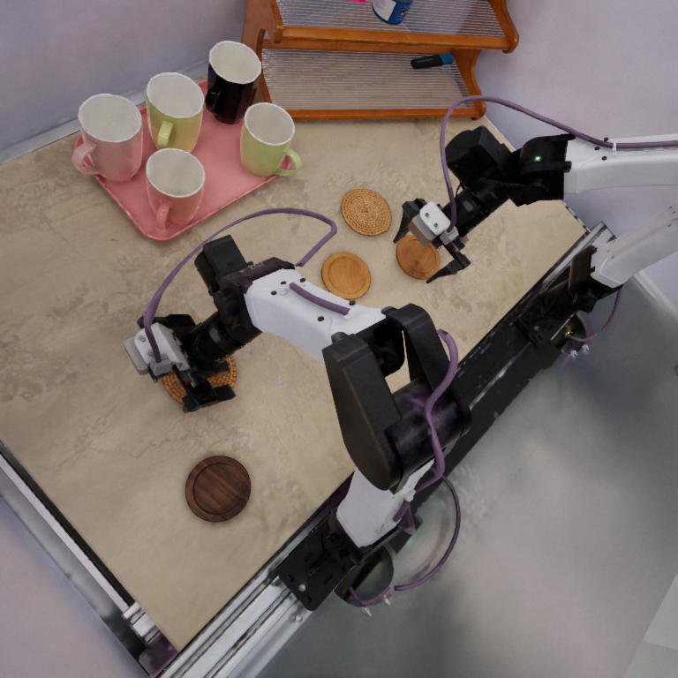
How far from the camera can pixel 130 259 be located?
0.783m

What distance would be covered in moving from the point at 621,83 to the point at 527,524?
0.836 m

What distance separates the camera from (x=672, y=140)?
0.620m

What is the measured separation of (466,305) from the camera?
96.2 cm

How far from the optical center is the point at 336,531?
629 mm

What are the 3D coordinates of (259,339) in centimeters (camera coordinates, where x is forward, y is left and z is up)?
(81.0, 12.7, -0.1)

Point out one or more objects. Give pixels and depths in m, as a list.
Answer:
- plain tan coaster [341, 274]: 0.888 m
- light pink cup [115, 146]: 0.716 m
- black cup [236, 92]: 0.824 m
- dark brown coaster [227, 496]: 0.716 m
- woven tan coaster [371, 218]: 0.945 m
- light green cup [259, 129]: 0.874 m

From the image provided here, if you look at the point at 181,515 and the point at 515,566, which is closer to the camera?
the point at 181,515

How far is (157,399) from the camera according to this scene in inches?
28.84

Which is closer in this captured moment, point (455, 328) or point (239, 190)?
point (239, 190)

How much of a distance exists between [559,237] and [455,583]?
0.737m

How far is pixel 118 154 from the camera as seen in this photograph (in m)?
0.731

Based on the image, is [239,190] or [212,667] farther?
[239,190]

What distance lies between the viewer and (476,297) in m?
0.975

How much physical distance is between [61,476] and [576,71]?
3.773 feet

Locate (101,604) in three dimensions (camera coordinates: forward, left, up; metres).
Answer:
(0.678, 0.318, -0.354)

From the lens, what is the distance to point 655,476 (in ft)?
3.179

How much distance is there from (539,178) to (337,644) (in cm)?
69.6
